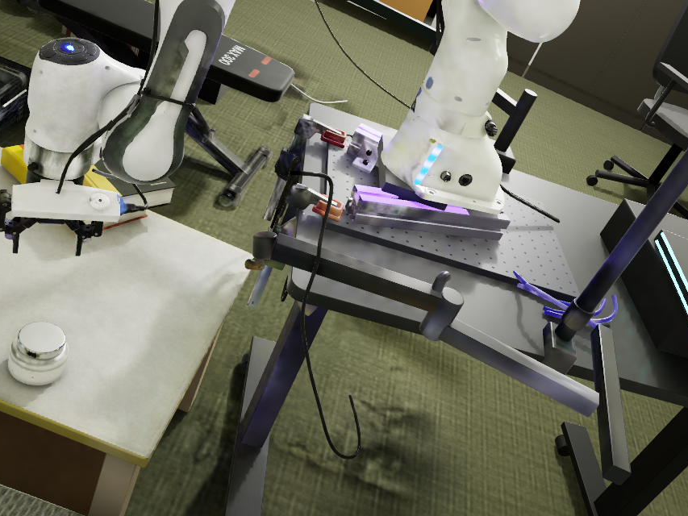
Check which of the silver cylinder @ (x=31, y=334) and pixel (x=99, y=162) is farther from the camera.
pixel (x=99, y=162)
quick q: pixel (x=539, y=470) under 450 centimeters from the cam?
Yep.
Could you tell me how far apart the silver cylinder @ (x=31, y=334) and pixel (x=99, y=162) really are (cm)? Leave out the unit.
45
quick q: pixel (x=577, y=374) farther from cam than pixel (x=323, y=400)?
Nope.
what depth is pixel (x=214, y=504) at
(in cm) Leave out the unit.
152
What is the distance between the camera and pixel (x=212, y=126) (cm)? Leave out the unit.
277
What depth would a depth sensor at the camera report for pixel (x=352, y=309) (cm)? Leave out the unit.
100
